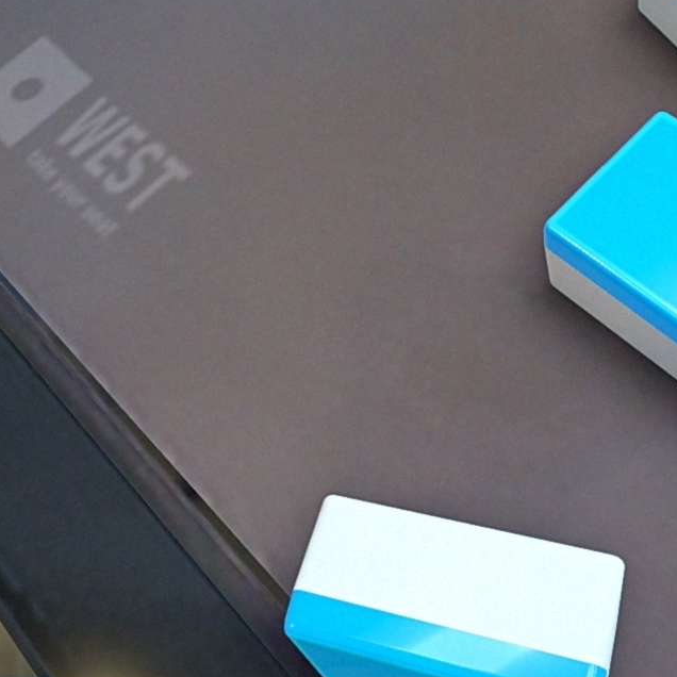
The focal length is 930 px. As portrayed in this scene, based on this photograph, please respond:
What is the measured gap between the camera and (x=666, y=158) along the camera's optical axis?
0.183 metres

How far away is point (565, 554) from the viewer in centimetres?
14.7

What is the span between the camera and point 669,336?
6.91 inches

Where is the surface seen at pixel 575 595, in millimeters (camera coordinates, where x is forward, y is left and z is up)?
(143, -37, -40)

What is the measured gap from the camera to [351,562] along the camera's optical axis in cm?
15.4

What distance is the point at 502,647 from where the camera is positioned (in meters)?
0.141

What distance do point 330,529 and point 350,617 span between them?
0.016 m

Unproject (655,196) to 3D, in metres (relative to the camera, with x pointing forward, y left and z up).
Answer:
(0.180, -0.062, 0.028)

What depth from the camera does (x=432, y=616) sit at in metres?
0.146

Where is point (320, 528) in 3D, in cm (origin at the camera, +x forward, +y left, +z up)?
(15.8, 0.3, -3.2)

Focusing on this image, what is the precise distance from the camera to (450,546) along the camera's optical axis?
152 mm

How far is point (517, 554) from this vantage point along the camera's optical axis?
14.9 cm

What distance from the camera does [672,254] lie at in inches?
6.87
